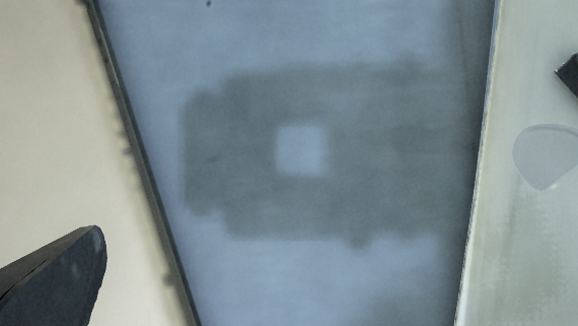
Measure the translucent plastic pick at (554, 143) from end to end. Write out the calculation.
True size: about 1.7 cm
Edges: (518, 171), (575, 128)
Apparent size = sqrt((575 - 518)^2 + (171 - 128)^2) = 71 px
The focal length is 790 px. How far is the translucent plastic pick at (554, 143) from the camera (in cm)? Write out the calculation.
Distance from the camera = focal length * true size / apparent size = 790 * 1.7 / 71 = 18.9 cm
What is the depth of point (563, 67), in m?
0.191
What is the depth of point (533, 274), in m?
0.194
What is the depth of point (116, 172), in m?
0.190
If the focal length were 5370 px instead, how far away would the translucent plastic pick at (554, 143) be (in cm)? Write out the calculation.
Distance from the camera = focal length * true size / apparent size = 5370 * 1.7 / 71 = 128.6 cm
